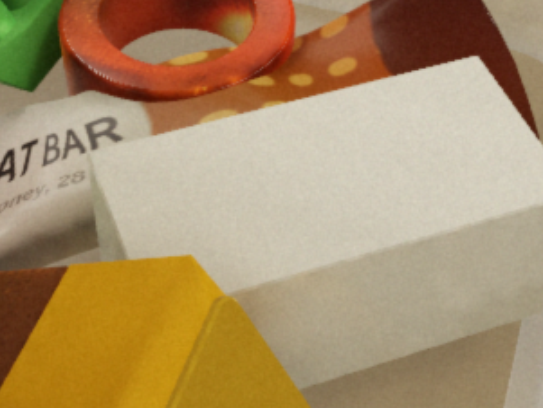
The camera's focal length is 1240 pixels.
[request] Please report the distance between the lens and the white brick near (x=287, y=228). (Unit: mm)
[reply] 172
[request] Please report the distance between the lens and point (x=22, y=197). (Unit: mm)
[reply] 202
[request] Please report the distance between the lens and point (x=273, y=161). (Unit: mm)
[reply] 181
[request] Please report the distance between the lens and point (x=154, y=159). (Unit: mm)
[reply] 181
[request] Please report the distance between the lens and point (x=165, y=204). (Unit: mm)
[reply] 175
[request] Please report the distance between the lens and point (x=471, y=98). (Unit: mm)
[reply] 190
